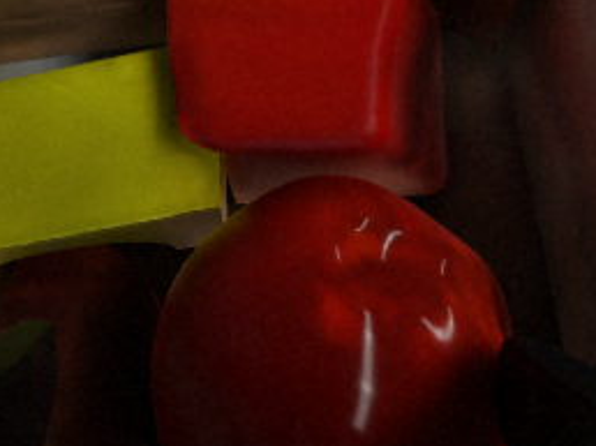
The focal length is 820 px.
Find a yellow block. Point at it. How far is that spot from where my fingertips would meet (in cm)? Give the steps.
Where the fingertips would meet: at (275, 368), depth ≈ 11.0 cm
Yellow block: at (118, 169), depth ≈ 13.9 cm
Forward = object depth − fingertip depth = 13.9 − 11.0 = 2.9 cm
Right of the fingertips ≈ -2.4 cm
Down from the fingertips ≈ -2.6 cm
Straight-line distance = √(forward² + right² + down²) = √(2.9² + (-2.4)² + (-2.6)²) = 4.6 cm
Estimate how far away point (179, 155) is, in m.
0.138
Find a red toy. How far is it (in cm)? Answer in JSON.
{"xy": [276, 45], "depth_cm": 13.0}
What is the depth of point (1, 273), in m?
0.167
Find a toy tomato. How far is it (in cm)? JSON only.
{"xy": [333, 394], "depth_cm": 10.5}
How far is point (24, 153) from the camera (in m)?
0.142
